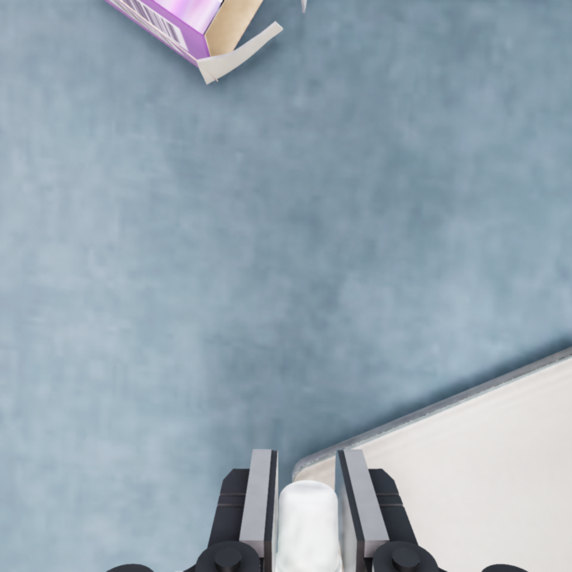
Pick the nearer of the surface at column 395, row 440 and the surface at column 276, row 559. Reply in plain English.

The surface at column 276, row 559, it seems.

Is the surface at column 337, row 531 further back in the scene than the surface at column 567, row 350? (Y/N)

N

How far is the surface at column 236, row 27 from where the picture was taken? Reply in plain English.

It's roughly 20.1 centimeters from the lens.

